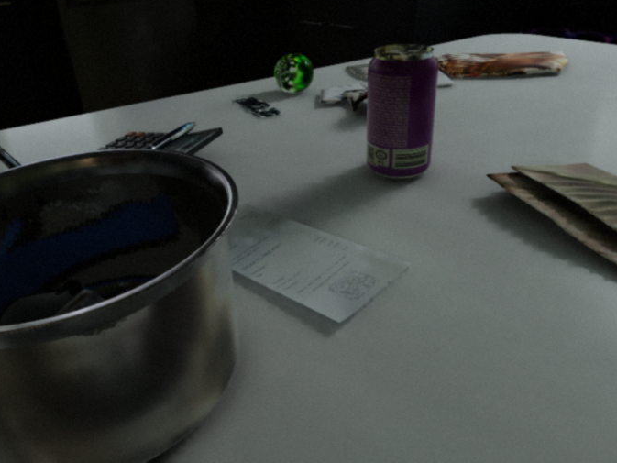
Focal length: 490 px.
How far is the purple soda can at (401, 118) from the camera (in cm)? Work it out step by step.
Real span ≈ 13.3 cm
Edge pixels: (400, 177), (403, 44)
Apparent span = √((403 − 400)² + (177 − 44)²) = 133 px
Depth = focal length × real span / apparent span = 490 × 13.3 / 133 = 49.0 cm
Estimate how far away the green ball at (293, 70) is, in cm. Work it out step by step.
Real span ≈ 6.2 cm
Edge pixels: (293, 53), (293, 93)
Apparent span = 93 − 53 = 40 px
Depth = focal length × real span / apparent span = 490 × 6.2 / 40 = 76.0 cm
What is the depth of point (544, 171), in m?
0.451
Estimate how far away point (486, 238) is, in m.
0.392
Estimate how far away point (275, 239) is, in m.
0.407
